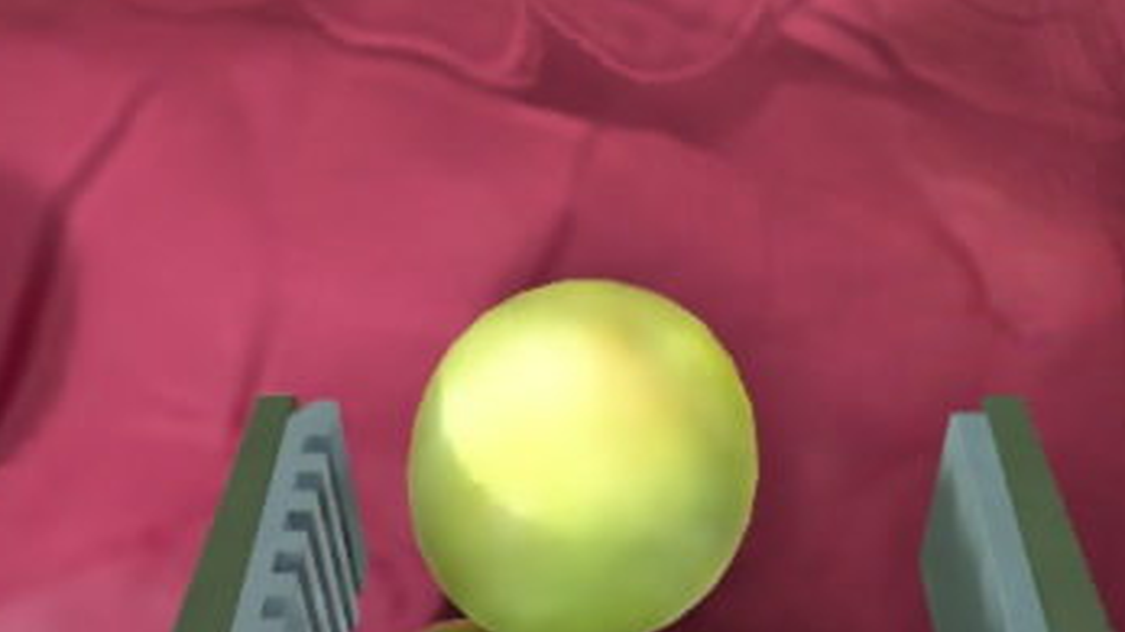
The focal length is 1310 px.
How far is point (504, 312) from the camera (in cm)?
12.5
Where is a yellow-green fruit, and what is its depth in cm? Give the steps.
Location: (581, 507)
Edge pixels: (408, 466), (757, 466)
Apparent size = 757 - 408 = 349 px
Physical size ≈ 3.3 cm
Depth = focal length · physical size / apparent size = 1310 · 3.3 / 349 = 12.4 cm
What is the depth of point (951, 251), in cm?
16.5
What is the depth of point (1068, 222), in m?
0.176
